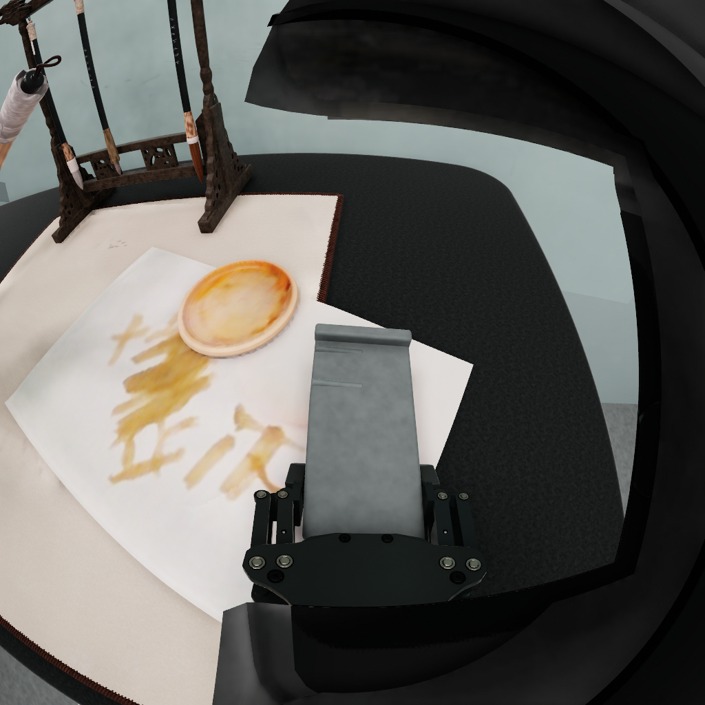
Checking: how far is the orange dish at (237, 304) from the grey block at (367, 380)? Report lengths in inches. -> About 5.6 inches
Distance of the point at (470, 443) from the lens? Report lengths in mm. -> About 216 millimeters
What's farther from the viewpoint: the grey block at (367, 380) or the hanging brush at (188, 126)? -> The hanging brush
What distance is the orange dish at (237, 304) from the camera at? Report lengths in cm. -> About 27.3 centimeters
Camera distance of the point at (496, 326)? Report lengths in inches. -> About 10.9 inches
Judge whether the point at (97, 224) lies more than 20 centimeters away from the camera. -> Yes
